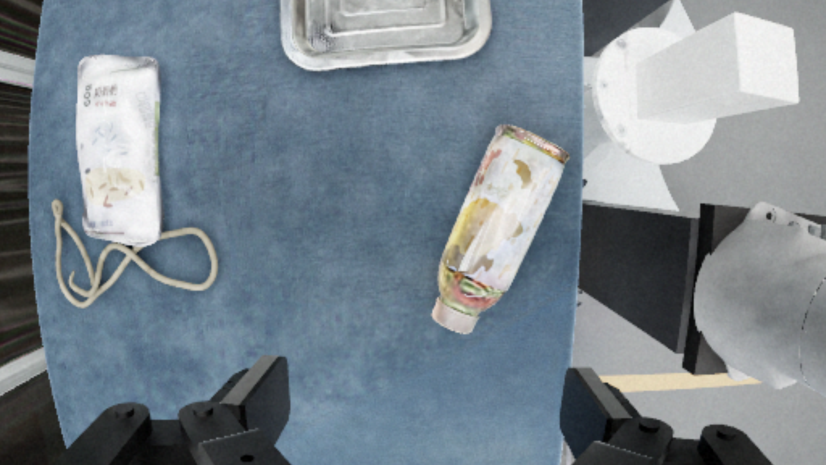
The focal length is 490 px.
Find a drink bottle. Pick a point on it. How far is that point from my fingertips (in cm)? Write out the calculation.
Where the fingertips would meet: pixel (426, 385), depth ≈ 15.1 cm
Drink bottle: pixel (507, 186), depth ≈ 36.3 cm
Forward = object depth − fingertip depth = 36.3 − 15.1 = 21.2 cm
Right of the fingertips ≈ 5.6 cm
Down from the fingertips ≈ -9.8 cm
Straight-line distance = √(forward² + right² + down²) = √(21.2² + 5.6² + (-9.8)²) = 24.0 cm
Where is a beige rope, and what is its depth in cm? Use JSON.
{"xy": [92, 293], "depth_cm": 40.9}
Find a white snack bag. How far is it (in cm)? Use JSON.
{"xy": [134, 213], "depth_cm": 39.1}
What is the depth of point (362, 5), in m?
0.391
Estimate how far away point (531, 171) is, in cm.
36.2
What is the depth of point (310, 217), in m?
0.421
